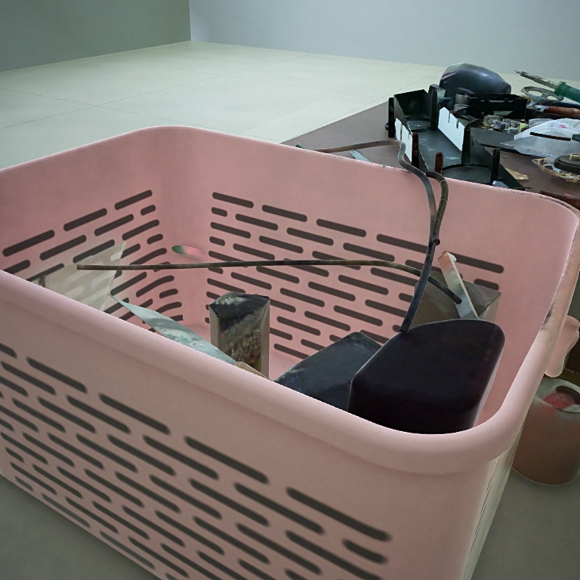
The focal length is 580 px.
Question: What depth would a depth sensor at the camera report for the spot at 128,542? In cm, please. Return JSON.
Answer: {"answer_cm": 42.8}

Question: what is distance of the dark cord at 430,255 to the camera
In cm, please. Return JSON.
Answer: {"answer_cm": 40.9}

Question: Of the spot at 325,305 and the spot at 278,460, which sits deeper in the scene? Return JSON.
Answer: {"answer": "spot at 325,305"}

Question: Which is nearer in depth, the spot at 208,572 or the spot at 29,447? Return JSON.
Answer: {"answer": "spot at 208,572"}

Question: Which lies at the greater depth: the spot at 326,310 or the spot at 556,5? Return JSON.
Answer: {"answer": "spot at 556,5"}

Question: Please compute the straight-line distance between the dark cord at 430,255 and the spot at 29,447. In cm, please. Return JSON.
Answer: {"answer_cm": 33.3}

